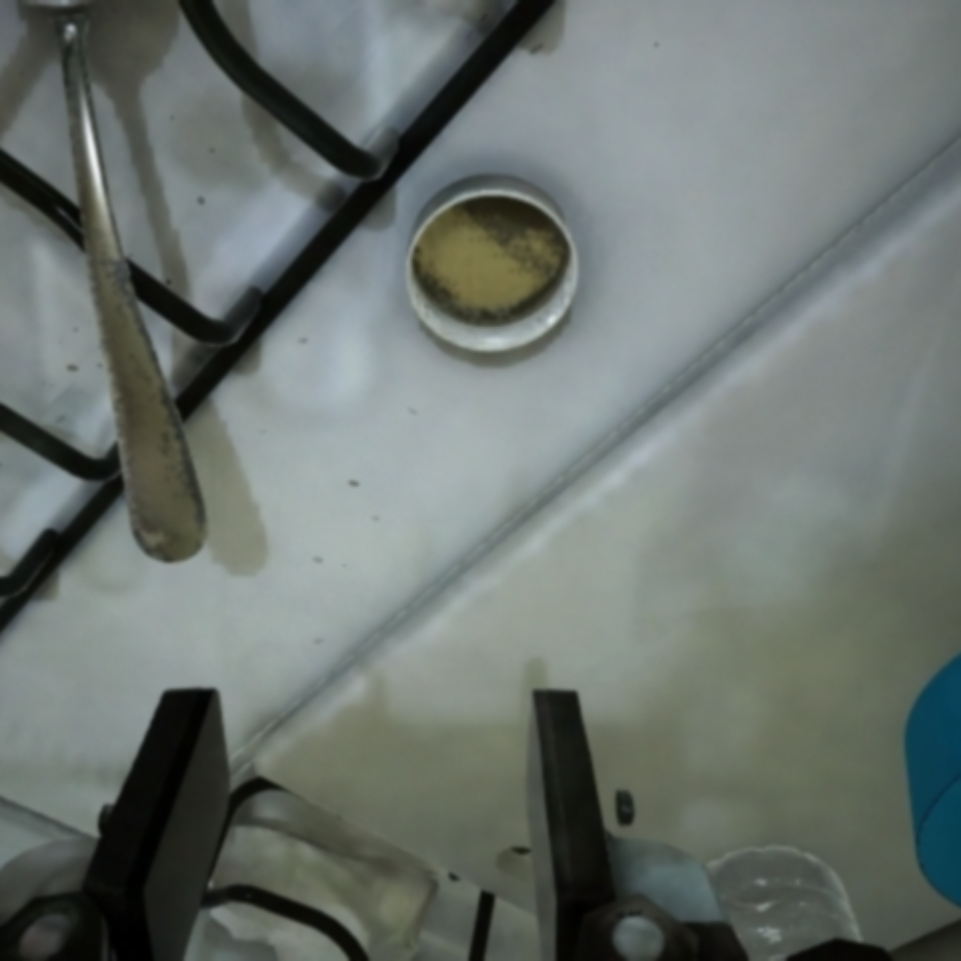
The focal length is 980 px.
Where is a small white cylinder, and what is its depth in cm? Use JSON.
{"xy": [501, 229], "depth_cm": 25.3}
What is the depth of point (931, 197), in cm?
24.2
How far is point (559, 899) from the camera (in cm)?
10.5
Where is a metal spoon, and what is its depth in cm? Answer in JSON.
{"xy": [163, 535], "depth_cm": 24.7}
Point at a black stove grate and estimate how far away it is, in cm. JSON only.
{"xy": [377, 155], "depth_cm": 22.4}
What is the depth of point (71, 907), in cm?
10.1
